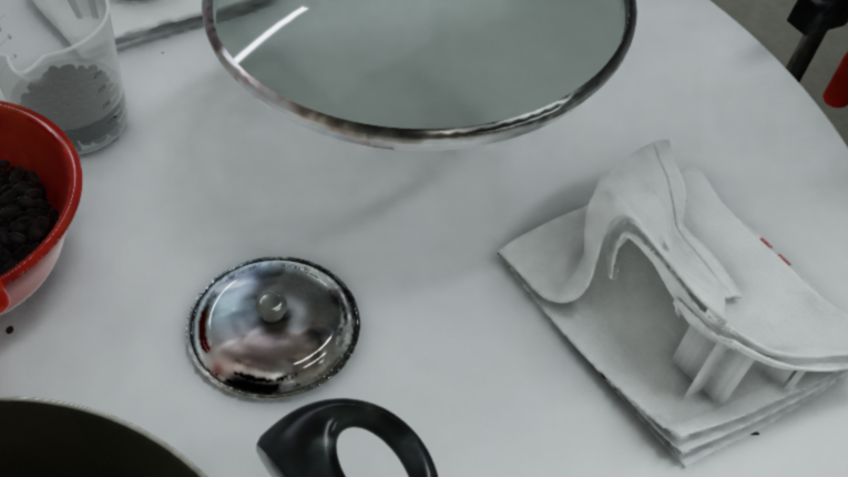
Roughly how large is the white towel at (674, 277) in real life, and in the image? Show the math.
Real size ≈ 15.9 cm
Opposite edges: (595, 189), (792, 410)
Apparent size = √((792 - 595)² + (410 - 189)²) = 296 px
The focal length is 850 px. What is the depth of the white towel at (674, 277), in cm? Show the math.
Depth = focal length · real size / apparent size = 850 · 15.9 / 296 = 45.7 cm
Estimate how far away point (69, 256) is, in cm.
51.3
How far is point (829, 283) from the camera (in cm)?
51.9
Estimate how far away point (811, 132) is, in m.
0.598
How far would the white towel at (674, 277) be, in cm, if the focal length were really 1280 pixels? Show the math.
Depth = focal length · real size / apparent size = 1280 · 15.9 / 296 = 68.8 cm
